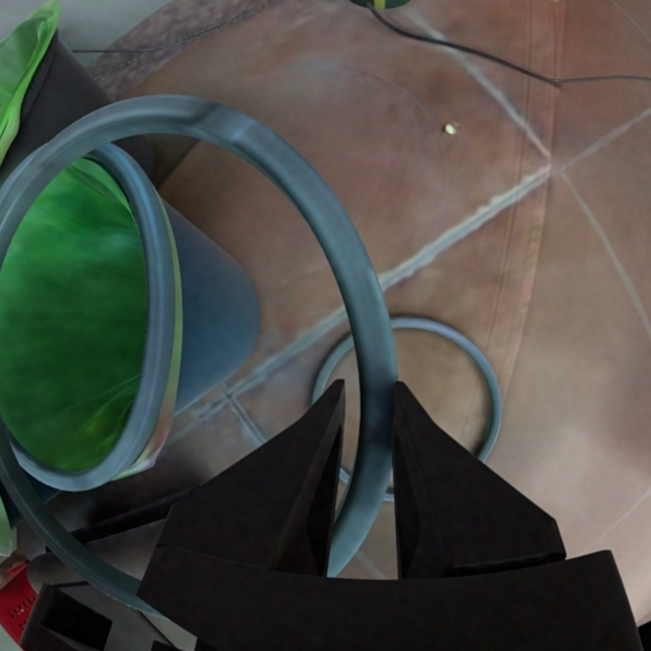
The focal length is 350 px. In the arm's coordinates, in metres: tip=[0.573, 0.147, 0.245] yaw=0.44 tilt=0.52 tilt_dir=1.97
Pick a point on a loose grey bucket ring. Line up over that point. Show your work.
Loose grey bucket ring: pixel (480, 454)
Spot straight below the gripper: (366, 338)
Gap right in the image ≈ 0.164 m
Gap up in the image ≈ -0.158 m
Image right, in the arm's axes = (cos(yaw), sin(yaw)) = (cos(0.44), sin(0.44)) = (0.905, 0.426)
Image up, in the arm's axes = (-sin(yaw), cos(yaw)) = (-0.426, 0.905)
Move = gap right * image right + gap up * image up = 0.164 * (0.905, 0.426) + (-0.158) * (-0.426, 0.905) = (0.216, -0.073) m
Target = tip + move = (0.573, 0.147) + (0.216, -0.073) = (0.789, 0.074) m
Length of the move = sqrt(0.216^2 + (-0.073)^2) = 0.228 m
Lined up to begin with (within 0.02 m)? 0.228 >= 0.02, so no
